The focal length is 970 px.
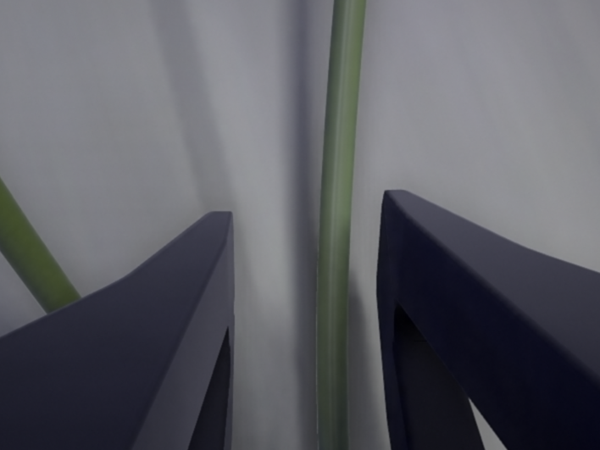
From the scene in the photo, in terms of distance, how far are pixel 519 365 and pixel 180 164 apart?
0.08 m

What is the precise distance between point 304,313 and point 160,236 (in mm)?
23

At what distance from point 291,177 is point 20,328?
7.6 cm

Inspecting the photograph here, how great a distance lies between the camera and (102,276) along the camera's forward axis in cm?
13.2

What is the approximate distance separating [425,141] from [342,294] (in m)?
0.03

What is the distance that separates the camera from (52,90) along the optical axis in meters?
0.14

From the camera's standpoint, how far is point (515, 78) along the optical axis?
0.462 feet

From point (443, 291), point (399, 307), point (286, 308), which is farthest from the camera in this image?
point (286, 308)

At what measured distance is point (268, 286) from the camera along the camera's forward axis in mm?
133

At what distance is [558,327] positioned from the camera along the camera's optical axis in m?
0.06

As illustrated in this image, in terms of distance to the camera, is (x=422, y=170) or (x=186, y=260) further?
(x=422, y=170)

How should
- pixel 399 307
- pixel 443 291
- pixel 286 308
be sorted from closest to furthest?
pixel 443 291 → pixel 399 307 → pixel 286 308

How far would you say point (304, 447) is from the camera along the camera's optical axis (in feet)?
0.42

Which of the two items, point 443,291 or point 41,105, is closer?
point 443,291

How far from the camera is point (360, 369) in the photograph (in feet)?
0.43

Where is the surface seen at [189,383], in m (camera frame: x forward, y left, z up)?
(0.068, 0.008, -0.011)

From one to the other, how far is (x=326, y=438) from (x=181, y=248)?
3.8cm

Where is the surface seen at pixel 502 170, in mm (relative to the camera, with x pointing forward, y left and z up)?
(138, -29, 8)

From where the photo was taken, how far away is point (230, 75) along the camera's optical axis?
13.9 cm

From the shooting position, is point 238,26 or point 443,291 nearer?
point 443,291

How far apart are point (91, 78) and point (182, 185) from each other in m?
0.02

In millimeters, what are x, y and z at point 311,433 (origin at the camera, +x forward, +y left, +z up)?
(129, -1, -28)

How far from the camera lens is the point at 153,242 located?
13.4cm
